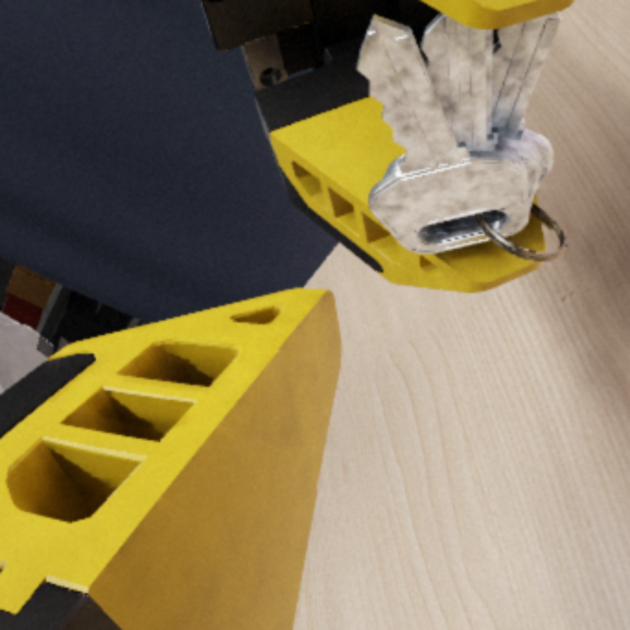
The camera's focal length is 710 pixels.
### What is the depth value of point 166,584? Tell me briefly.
Approximately 0.06 metres.

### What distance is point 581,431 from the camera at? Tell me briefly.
It's roughly 0.23 metres from the lens.

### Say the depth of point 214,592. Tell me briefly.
Somewhere near 0.07 metres.

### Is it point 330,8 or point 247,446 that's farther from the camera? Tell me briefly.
Looks like point 330,8.

